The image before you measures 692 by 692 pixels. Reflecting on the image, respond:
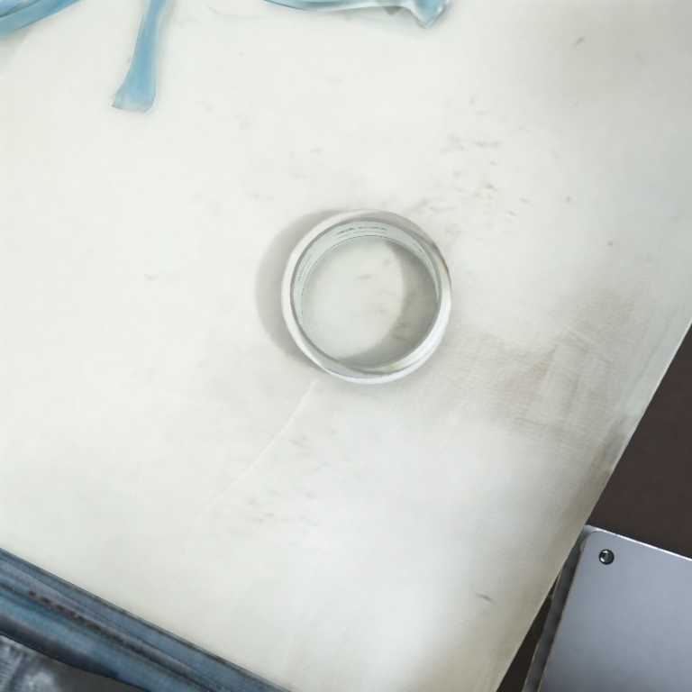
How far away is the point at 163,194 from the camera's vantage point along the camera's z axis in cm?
69.7

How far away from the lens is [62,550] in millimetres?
682

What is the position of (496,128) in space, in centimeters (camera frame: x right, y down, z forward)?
(8.6, -12.3, 68.7)

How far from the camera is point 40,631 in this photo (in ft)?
2.20

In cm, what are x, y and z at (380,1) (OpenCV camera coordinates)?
(2.0, -19.7, 69.2)

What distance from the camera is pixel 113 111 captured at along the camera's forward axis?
2.307ft

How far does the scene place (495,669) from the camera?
2.165 feet

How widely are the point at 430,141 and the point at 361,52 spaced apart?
6.5 cm

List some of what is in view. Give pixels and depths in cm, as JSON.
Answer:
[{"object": "tape roll", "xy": [390, 230], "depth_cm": 65.1}, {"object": "mailer", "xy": [24, 581], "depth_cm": 67.8}]

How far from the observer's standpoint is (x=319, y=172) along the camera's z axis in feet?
2.27

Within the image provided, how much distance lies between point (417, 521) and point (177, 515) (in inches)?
5.30

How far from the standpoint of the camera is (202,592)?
674mm

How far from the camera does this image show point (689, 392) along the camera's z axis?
135.8cm

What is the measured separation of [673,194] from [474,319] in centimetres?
13.1

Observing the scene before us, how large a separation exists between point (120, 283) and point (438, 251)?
18.8cm
